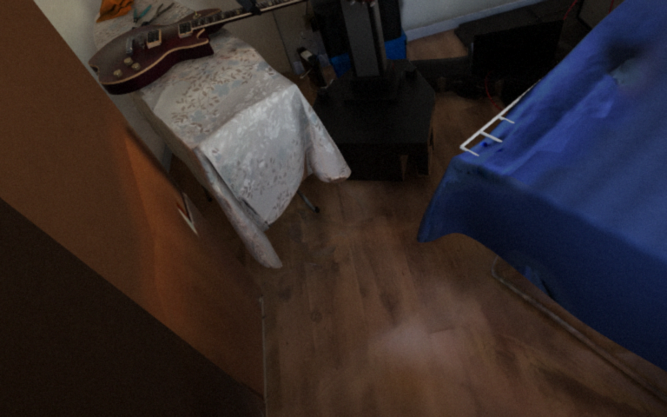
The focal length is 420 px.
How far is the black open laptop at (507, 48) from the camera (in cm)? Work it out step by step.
Physical span ≈ 42.8 cm
Opposite edges: (468, 55), (559, 40)
Apparent span = sqrt((559 - 468)^2 + (55 - 40)^2) = 92 px
Distance = focal length * physical span / apparent span = 420 * 42.8 / 92 = 195.4 cm
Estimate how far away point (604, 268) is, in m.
0.808
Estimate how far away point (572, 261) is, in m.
0.866
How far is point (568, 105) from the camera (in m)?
0.976
